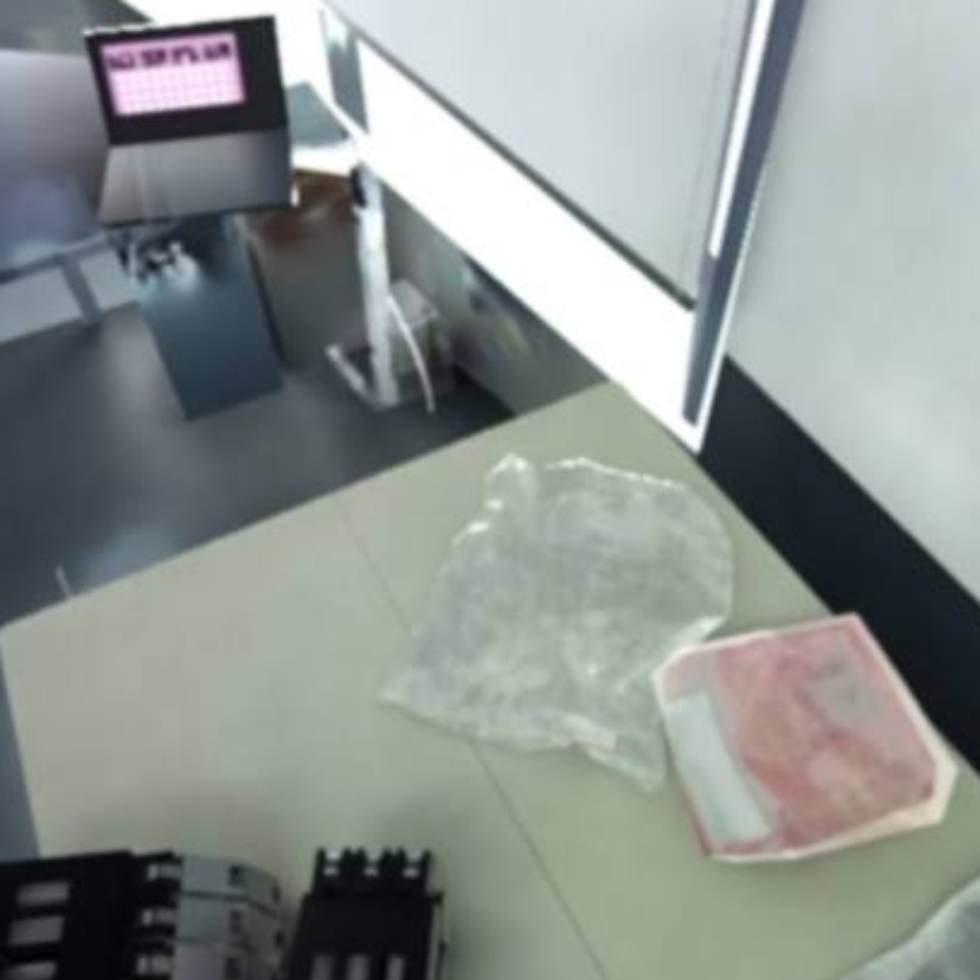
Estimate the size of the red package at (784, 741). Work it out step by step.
Physical size ≈ 23.0 cm
Edge pixels: (676, 769), (919, 708)
Size in pixels = √((919 - 676)² + (769 - 708)²) = 251 px
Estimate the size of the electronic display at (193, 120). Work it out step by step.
Physical size ≈ 33.8 cm
Edge pixels: (106, 129), (288, 111)
Size in pixels = √((288 - 106)² + (129 - 111)²) = 183 px
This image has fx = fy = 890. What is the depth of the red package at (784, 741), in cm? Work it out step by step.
Distance from the camera = focal length · physical size / size in pixels = 890 · 23.0 / 251 = 81.6 cm
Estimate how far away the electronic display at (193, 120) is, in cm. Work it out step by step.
Distance from the camera = focal length · physical size / size in pixels = 890 · 33.8 / 183 = 164.4 cm
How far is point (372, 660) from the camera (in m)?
0.93
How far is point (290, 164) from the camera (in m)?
1.62
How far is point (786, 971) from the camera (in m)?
0.74
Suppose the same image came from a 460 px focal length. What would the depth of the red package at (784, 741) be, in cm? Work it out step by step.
Distance from the camera = focal length · physical size / size in pixels = 460 · 23.0 / 251 = 42.2 cm
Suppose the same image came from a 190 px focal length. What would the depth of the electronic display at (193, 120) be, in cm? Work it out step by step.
Distance from the camera = focal length · physical size / size in pixels = 190 · 33.8 / 183 = 35.1 cm
